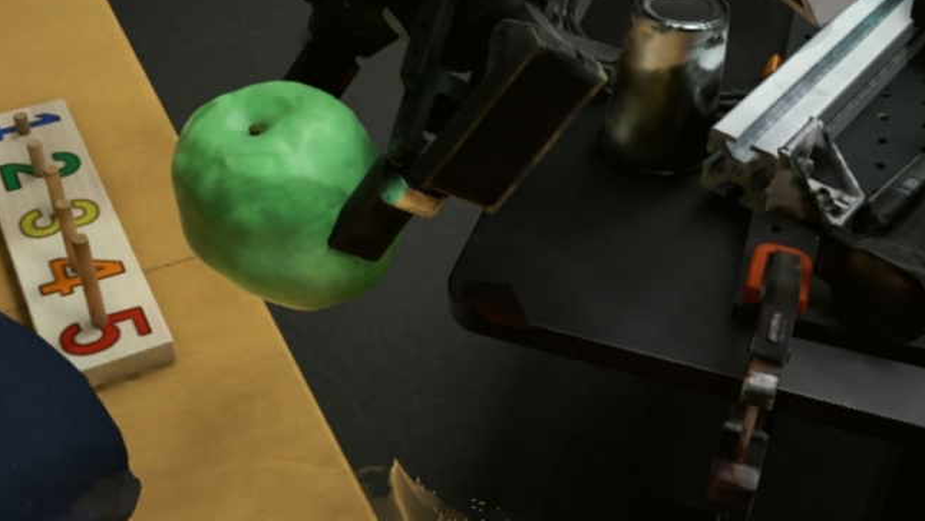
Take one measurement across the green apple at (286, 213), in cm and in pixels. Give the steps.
Physical size ≈ 8.1 cm
Opposite edges: (254, 84), (311, 309)
Size in the image = √((311 - 254)² + (309 - 84)²) = 232 px
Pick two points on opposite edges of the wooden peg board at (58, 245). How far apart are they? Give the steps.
Physical size ≈ 5.5 cm
Opposite edges: (13, 267), (117, 219)
Size in the image = √((117 - 13)² + (267 - 219)²) = 115 px
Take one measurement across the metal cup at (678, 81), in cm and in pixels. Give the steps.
Physical size ≈ 5.9 cm
Opposite edges: (615, 74), (721, 86)
Size in the image = √((721 - 615)² + (86 - 74)²) = 107 px
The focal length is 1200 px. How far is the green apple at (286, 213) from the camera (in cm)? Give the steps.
Distance = focal length · physical size / size in the image = 1200 · 8.1 / 232 = 41.9 cm
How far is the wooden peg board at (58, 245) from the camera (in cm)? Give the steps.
Distance = focal length · physical size / size in the image = 1200 · 5.5 / 115 = 57.4 cm
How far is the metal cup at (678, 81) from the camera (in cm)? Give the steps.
Distance = focal length · physical size / size in the image = 1200 · 5.9 / 107 = 66.2 cm
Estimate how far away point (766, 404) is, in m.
0.514
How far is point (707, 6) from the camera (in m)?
0.648
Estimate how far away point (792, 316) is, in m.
0.526
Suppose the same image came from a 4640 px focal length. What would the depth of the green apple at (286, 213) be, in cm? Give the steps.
Distance = focal length · physical size / size in the image = 4640 · 8.1 / 232 = 162.0 cm
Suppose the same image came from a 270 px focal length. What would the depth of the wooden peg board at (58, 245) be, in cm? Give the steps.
Distance = focal length · physical size / size in the image = 270 · 5.5 / 115 = 12.9 cm
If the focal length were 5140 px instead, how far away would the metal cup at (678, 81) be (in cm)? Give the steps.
Distance = focal length · physical size / size in the image = 5140 · 5.9 / 107 = 283.4 cm
